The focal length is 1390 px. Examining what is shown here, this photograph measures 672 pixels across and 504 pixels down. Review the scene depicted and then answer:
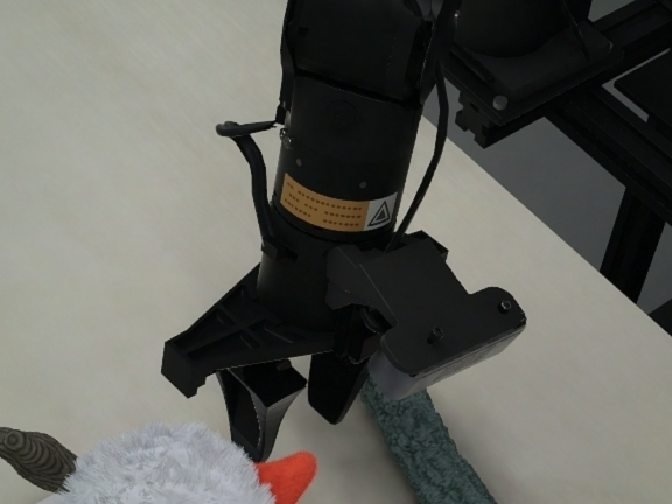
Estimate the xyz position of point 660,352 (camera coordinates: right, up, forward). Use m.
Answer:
(0.191, -0.059, 0.813)

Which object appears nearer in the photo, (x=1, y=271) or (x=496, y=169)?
(x=1, y=271)

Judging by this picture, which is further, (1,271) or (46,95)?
(46,95)

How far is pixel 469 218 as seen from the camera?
872 millimetres

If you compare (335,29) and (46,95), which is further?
(46,95)

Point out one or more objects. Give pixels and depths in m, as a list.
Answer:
- plush snowman (186, 475): 0.523 m

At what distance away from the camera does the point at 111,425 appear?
2.500ft

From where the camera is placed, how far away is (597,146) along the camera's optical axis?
945mm

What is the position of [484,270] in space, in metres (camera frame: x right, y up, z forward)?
(0.091, -0.011, 0.846)

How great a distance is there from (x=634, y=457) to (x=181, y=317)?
269 millimetres

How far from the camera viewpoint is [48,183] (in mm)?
872

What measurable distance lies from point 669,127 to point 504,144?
40.64 inches

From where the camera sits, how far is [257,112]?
922 mm

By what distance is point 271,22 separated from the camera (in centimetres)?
98.0

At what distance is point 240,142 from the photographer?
642 millimetres

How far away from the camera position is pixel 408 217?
603mm

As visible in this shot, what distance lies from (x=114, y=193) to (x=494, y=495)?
30.4 centimetres

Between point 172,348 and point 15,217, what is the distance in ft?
0.921
